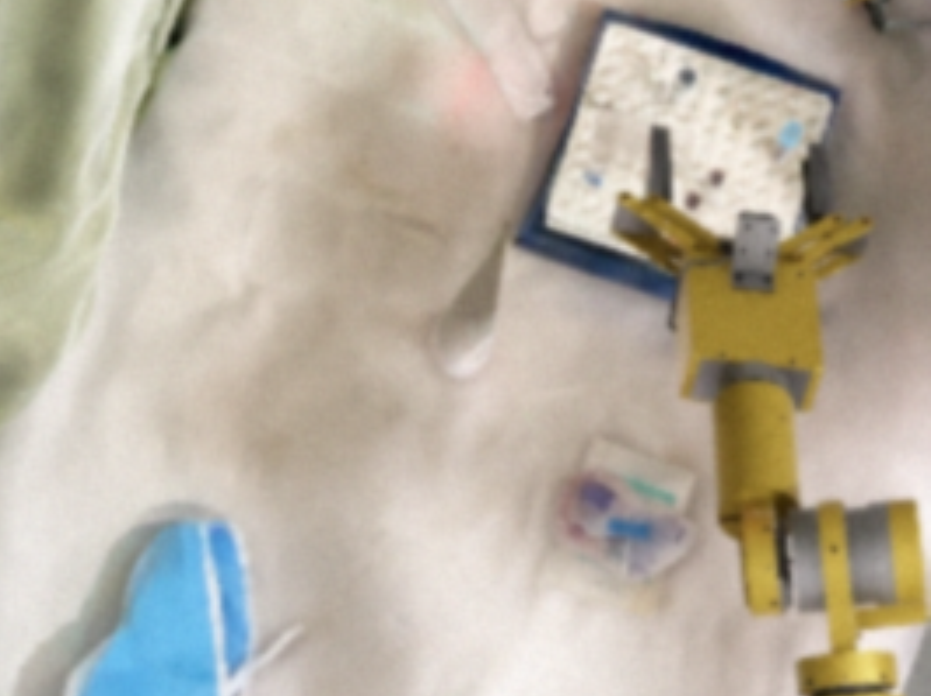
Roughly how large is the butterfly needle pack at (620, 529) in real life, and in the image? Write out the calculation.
Actual size ≈ 9.0 cm
Edges: (560, 490), (670, 562)
Size in pixels = sqrt((670 - 560)^2 + (562 - 490)^2) = 131 px
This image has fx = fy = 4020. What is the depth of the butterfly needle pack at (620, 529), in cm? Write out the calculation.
Depth = focal length * actual size / size in pixels = 4020 * 9.0 / 131 = 276.2 cm
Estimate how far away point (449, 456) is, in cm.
276.9
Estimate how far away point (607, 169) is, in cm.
281.0
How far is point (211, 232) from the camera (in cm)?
280.9
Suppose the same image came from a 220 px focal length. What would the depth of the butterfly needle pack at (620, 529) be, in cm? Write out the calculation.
Depth = focal length * actual size / size in pixels = 220 * 9.0 / 131 = 15.1 cm
